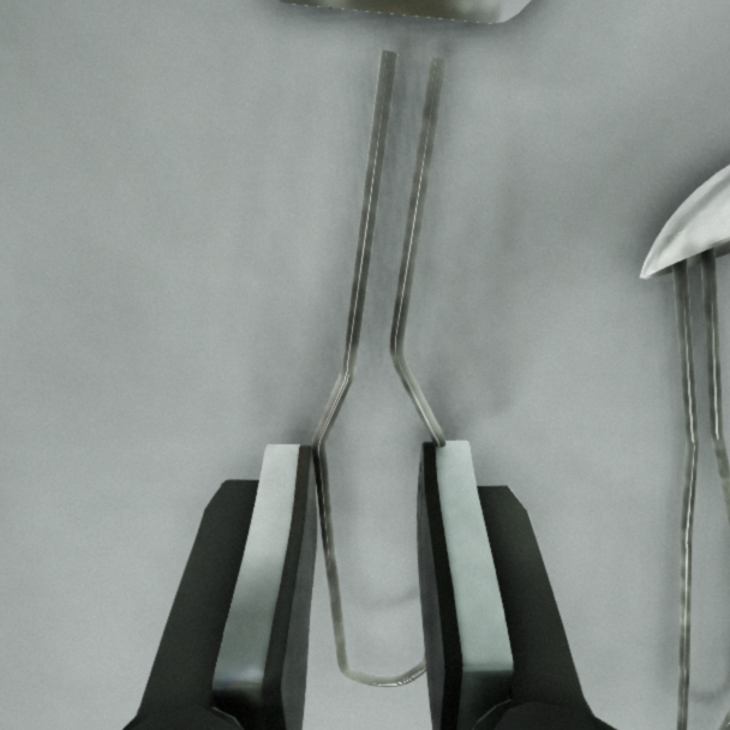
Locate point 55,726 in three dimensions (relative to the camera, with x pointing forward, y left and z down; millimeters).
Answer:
(140, 70, 82)

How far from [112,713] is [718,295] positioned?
0.482 ft

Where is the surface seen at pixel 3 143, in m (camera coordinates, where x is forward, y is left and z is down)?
(0.081, 0.047, -0.029)

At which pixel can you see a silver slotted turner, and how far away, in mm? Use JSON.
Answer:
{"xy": [337, 394], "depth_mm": 81}

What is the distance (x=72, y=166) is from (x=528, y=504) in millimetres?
89

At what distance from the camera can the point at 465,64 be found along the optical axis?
7.6cm

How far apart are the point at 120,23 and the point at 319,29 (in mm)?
24

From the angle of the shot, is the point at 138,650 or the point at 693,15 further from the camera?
the point at 138,650

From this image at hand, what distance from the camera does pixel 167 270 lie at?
89 mm

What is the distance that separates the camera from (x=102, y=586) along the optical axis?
119 millimetres

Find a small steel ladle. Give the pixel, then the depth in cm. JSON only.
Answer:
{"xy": [717, 223], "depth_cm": 6.2}

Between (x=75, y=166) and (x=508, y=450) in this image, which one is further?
(x=508, y=450)

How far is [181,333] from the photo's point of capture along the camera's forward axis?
9.4cm

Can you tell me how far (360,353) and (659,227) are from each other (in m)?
0.05

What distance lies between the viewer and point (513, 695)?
0.06 metres

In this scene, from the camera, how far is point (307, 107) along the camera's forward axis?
0.259ft

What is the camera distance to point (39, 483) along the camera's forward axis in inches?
4.24

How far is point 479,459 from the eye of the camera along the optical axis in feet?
0.34

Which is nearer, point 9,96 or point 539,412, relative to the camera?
point 9,96
